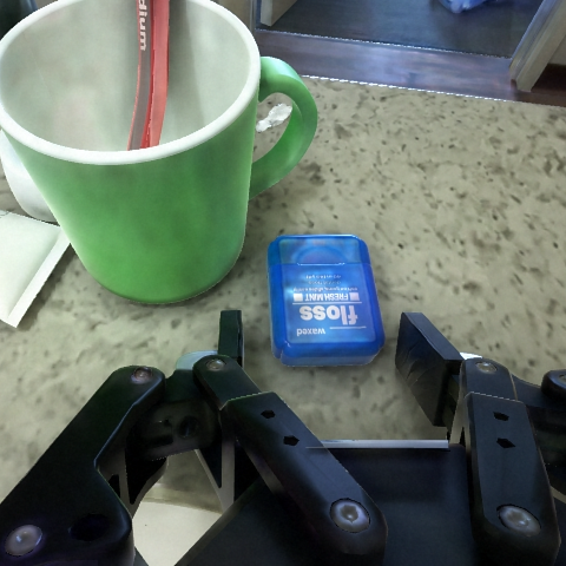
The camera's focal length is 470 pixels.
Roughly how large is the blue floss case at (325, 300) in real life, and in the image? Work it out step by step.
Physical size ≈ 5.2 cm
Edge pixels: (321, 234), (329, 365)
Size in the image = sqrt((329 - 321)^2 + (365 - 234)^2) = 131 px
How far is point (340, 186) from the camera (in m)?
0.222
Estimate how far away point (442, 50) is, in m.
1.662
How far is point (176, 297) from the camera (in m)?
0.180
